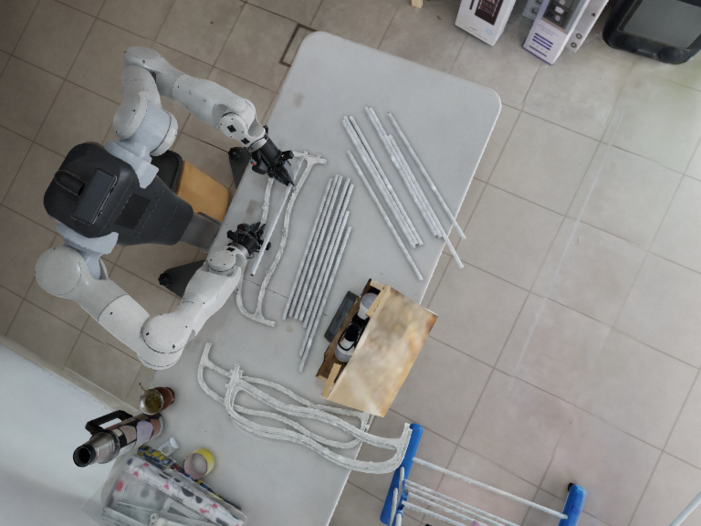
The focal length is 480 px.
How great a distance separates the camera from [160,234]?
136.1 centimetres

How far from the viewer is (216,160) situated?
7.948 ft

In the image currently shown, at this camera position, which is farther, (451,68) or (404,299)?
(451,68)

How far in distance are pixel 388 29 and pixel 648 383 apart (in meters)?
2.017

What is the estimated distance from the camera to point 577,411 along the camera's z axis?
2.074 meters

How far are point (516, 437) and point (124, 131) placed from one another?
6.299 ft

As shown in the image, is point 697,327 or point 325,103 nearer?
point 325,103

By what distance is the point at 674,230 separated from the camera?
209.2cm

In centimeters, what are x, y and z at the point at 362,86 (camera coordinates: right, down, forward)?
(4.2, -59.6, 161.3)

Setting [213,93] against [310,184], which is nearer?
[213,93]

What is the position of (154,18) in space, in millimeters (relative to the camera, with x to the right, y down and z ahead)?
(-1046, -1304, 2553)

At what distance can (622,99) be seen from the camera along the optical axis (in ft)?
7.145

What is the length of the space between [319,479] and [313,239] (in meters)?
0.763

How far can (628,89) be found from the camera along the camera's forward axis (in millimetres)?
2178

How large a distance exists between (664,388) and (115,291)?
7.047ft

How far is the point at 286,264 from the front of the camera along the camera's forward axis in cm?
158.8

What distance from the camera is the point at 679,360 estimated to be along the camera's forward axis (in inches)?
80.24
